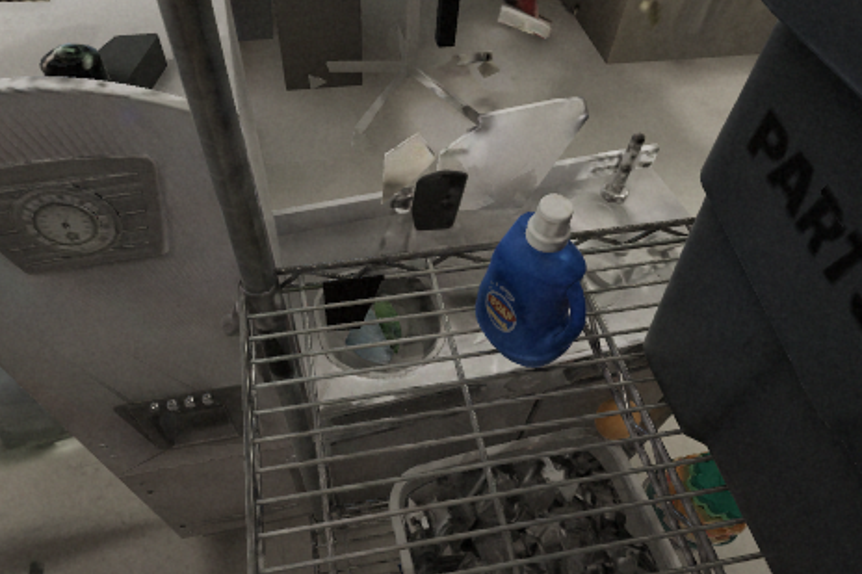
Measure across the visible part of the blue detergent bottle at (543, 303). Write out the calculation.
Physical span ≈ 7.0 cm
Edges: (490, 261), (581, 333)
Apparent span = √((581 - 490)² + (333 - 261)²) = 116 px
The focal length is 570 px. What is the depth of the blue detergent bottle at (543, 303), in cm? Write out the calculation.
Depth = focal length · physical span / apparent span = 570 · 7.0 / 116 = 34.4 cm
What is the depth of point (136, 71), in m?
0.377
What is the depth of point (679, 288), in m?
0.337
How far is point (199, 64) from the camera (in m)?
0.280
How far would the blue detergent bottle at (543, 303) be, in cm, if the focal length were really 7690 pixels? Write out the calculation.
Depth = focal length · physical span / apparent span = 7690 · 7.0 / 116 = 464.1 cm
